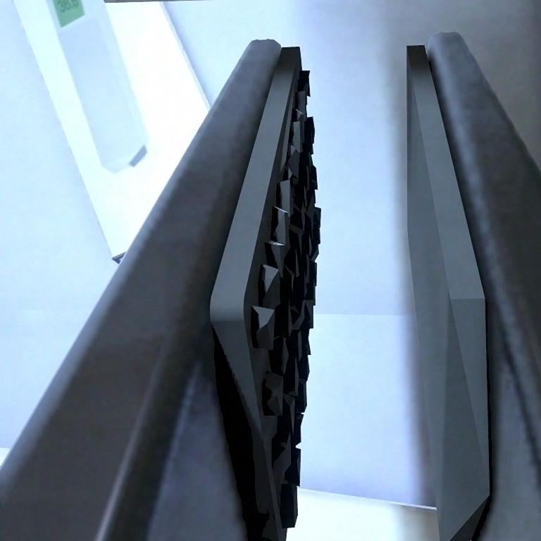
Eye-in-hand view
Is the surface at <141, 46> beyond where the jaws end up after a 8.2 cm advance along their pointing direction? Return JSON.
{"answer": true}
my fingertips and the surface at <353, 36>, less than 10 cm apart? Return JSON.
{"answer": false}
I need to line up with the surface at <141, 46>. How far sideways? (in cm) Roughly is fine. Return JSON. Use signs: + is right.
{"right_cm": -7}
